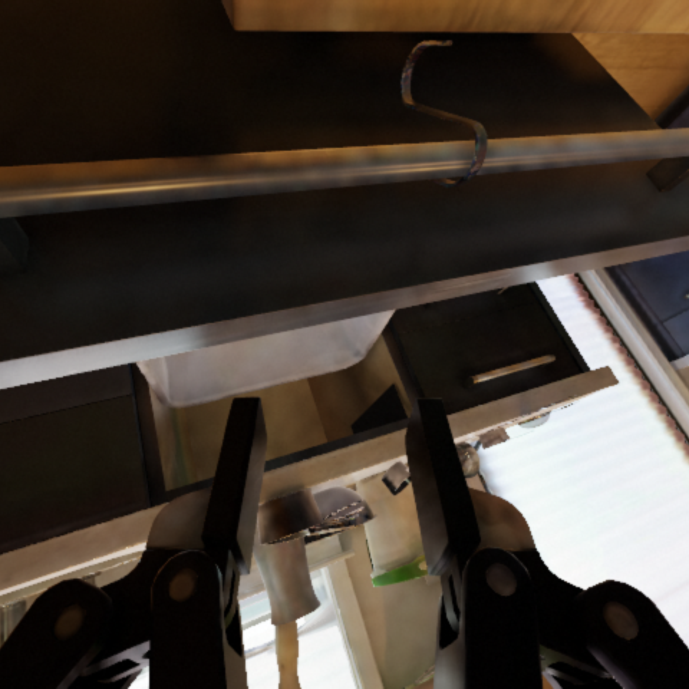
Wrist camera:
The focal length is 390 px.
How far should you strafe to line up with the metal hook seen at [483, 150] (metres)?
0.056 metres right
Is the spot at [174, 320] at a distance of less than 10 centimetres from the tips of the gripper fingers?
yes
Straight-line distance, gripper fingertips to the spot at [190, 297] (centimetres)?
around 6.7 centimetres
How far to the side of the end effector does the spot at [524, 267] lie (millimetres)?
88 millimetres right
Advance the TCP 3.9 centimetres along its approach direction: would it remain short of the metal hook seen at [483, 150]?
yes
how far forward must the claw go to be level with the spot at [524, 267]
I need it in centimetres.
around 8.5 centimetres
